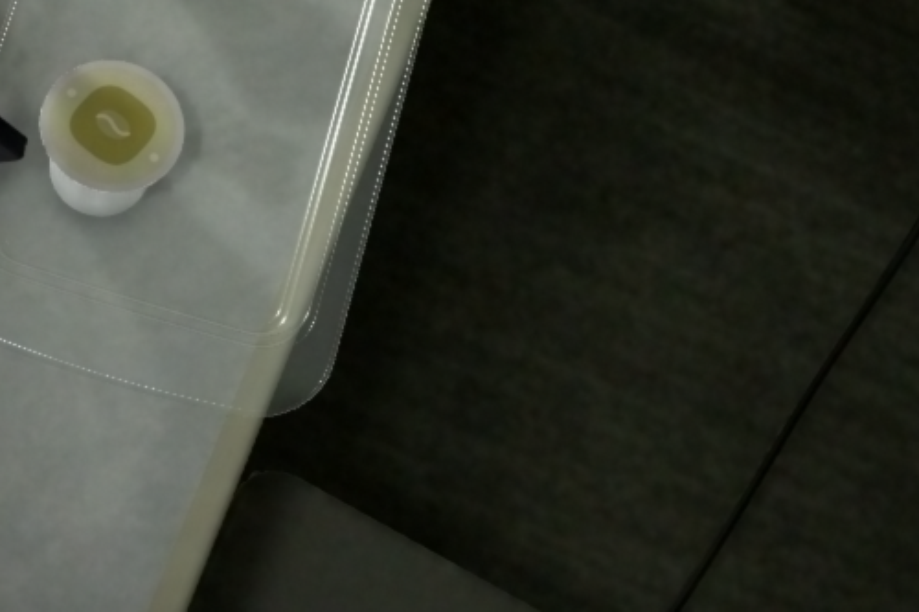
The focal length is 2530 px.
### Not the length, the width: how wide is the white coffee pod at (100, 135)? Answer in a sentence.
Measured across, the white coffee pod at (100, 135) comes to 0.057 m.

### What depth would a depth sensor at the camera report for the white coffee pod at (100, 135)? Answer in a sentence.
The z-distance from the camera to the white coffee pod at (100, 135) is 0.888 m.

